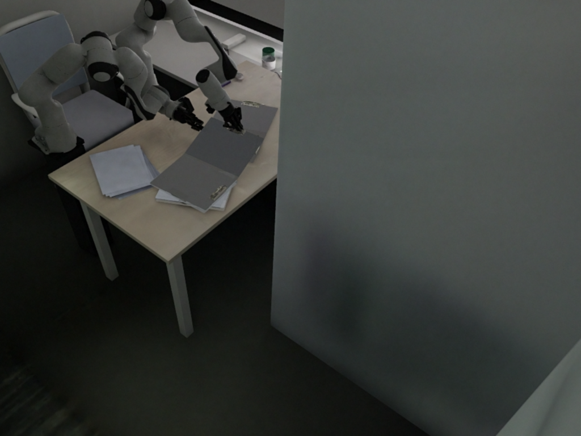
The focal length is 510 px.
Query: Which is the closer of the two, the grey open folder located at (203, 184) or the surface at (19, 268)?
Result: The grey open folder located at (203, 184) is closer.
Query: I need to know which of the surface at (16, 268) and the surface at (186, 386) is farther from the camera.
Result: I think the surface at (16, 268).
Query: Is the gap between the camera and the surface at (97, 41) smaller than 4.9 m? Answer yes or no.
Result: yes
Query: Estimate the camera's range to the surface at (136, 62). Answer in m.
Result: Around 2.18 m.
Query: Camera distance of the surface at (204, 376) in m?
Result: The camera is 2.48 m from the surface at (204, 376).
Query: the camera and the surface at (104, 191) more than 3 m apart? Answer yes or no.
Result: no
